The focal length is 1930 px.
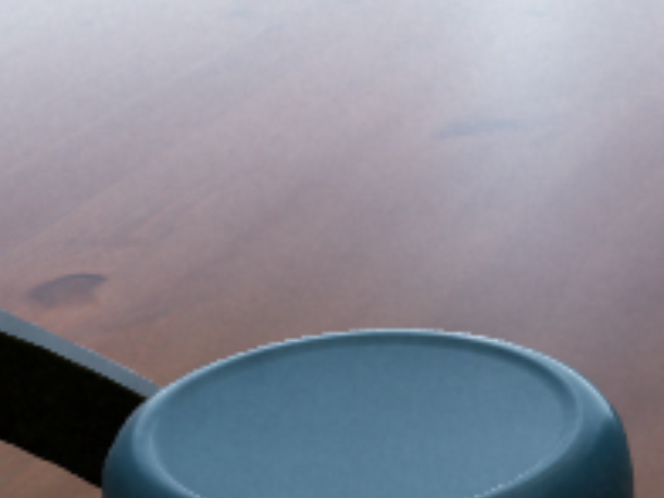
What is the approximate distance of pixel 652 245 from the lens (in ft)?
2.037

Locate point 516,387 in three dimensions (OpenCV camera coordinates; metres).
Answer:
(0.028, 0.022, 0.300)

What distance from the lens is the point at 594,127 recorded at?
752 millimetres

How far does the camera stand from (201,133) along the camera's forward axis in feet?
2.549

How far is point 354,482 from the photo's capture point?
0.902ft

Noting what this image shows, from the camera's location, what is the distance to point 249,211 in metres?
0.677

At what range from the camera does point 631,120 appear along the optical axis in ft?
2.487

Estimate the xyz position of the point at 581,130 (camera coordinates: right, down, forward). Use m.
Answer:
(0.094, -0.045, 0.749)

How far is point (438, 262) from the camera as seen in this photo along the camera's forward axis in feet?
2.024

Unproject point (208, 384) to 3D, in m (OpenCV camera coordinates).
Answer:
(-0.020, 0.022, 0.311)

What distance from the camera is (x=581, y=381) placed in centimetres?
29.9

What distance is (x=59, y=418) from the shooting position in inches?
13.24
